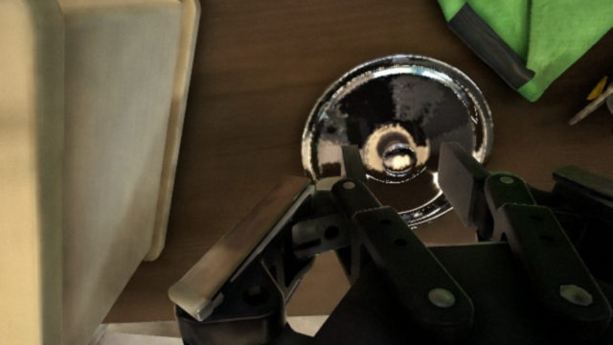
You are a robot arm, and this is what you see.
In terms of depth, which comes first from the camera: pixel [563, 259] or pixel [425, 158]?
[a] pixel [425, 158]
[b] pixel [563, 259]
[b] pixel [563, 259]

In terms of depth, which comes first from the camera: pixel [608, 215] or pixel [163, 66]?
[a] pixel [608, 215]
[b] pixel [163, 66]
[a] pixel [608, 215]

In terms of depth, which comes first from the camera: pixel [70, 314] or pixel [441, 141]?
[a] pixel [441, 141]
[b] pixel [70, 314]
[b] pixel [70, 314]

Measure how far pixel [441, 141] and pixel [551, 311] are from each other.
[a] 36.3 centimeters
[b] 21.4 centimeters
[c] 12.6 centimeters
[c] 12.6 centimeters

Pixel [425, 158] to pixel [608, 215], how far?
[a] 9.1 centimeters
[b] 14.5 centimeters
[a] 9.1 centimeters

